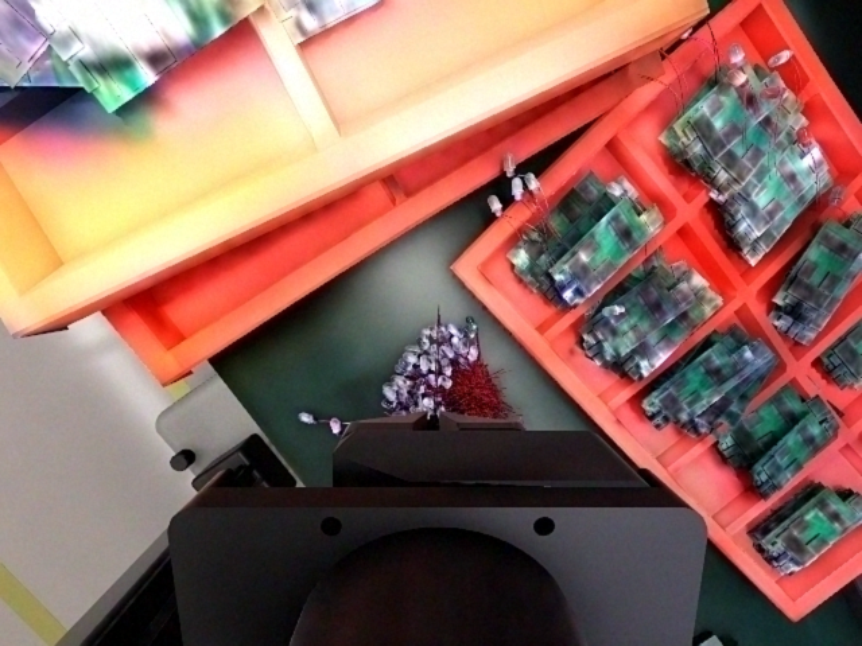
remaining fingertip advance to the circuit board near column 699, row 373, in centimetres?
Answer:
7.6
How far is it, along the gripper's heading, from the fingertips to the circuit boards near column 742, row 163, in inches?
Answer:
3.5
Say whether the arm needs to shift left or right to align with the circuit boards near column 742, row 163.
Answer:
right
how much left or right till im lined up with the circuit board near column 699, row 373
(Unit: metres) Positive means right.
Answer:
0.192
